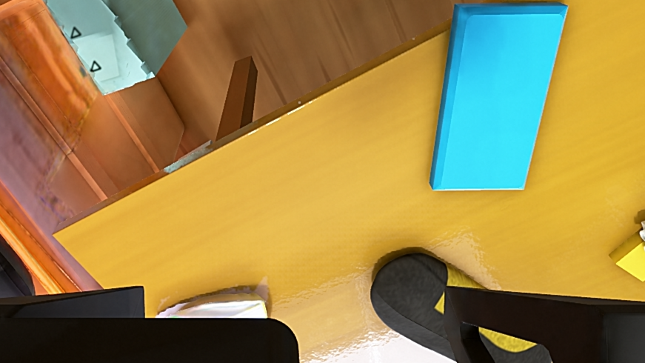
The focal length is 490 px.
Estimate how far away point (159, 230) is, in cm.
37.9
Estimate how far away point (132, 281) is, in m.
0.401
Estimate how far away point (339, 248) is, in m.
0.387
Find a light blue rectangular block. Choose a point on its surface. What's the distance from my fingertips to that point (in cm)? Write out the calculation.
Where the fingertips would meet: at (294, 306), depth ≈ 16.4 cm
Light blue rectangular block: at (510, 68), depth ≈ 30.7 cm
Ahead = object depth - fingertip depth = 30.7 - 16.4 = 14.3 cm
Right of the fingertips ≈ 13.9 cm
Down from the fingertips ≈ -9.6 cm
Total distance = √(ahead² + right² + down²) = √(14.3² + 13.9² + (-9.6)²) = 22.1 cm
